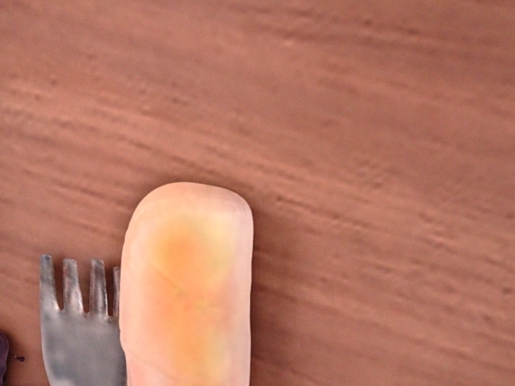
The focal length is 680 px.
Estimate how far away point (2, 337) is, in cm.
19.3
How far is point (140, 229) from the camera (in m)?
0.16
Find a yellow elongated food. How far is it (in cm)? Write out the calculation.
Position in the image: (186, 266)
Edges: (120, 283), (250, 286)
Size in the image = √((250 − 120)² + (286 − 283)²) = 130 px
Physical size ≈ 3.2 cm
Depth = focal length × physical size ÷ size in the image = 680 × 3.2 ÷ 130 = 16.7 cm
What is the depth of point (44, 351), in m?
0.19
